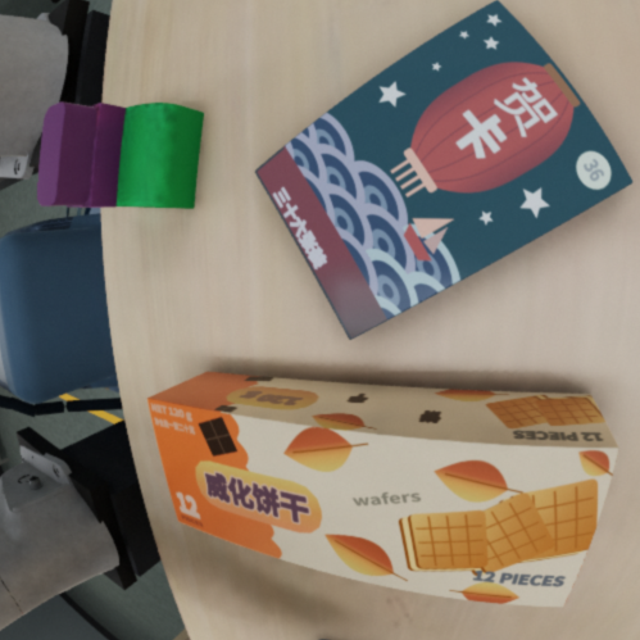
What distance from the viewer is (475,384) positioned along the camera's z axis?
0.18m

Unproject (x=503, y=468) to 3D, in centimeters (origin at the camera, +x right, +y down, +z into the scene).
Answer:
(6.7, 5.3, 12.3)

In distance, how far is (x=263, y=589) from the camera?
27.5 centimetres

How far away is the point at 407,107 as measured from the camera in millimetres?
148

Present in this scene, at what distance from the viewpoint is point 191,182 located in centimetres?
21.8

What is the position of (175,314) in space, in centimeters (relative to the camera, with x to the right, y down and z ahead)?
(-9.7, -0.4, 25.0)

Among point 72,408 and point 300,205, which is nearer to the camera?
point 300,205

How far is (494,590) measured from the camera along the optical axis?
0.429ft

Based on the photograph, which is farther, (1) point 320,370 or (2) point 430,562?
(1) point 320,370

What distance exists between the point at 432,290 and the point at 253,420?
9.6 centimetres

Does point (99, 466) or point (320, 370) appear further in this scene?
point (99, 466)

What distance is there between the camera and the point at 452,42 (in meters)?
0.13

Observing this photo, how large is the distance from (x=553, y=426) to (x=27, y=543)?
45.7 centimetres

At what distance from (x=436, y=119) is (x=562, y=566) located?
0.19 m

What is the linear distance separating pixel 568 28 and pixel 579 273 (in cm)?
11.8

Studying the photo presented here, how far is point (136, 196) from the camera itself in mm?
198

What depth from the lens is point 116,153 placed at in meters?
0.19
